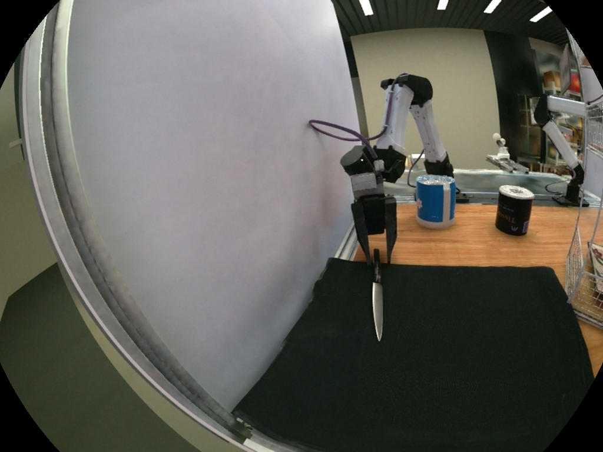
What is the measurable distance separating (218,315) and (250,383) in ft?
0.437

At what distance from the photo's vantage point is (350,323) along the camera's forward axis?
0.309m

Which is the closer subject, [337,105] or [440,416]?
[440,416]

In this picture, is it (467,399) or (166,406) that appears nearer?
(467,399)

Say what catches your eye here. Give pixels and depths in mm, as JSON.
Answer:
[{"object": "paper towel roll", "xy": [519, 207], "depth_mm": 361}, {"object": "knife", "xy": [377, 278], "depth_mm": 378}]

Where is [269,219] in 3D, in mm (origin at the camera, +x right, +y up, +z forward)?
(-44, 10, 320)

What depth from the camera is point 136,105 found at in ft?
0.436

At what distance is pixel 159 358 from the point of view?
134 millimetres

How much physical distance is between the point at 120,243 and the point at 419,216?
0.614 metres

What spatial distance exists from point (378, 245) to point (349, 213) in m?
0.249

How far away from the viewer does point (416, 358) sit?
0.743 feet

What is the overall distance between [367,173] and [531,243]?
1.481ft

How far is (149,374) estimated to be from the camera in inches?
4.58

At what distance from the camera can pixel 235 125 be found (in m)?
0.247

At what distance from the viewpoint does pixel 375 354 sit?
9.87 inches

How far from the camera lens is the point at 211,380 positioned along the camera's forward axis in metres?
0.204

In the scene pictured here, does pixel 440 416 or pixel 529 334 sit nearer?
pixel 440 416

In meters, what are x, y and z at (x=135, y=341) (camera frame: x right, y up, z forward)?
(-0.120, -0.084, 0.119)
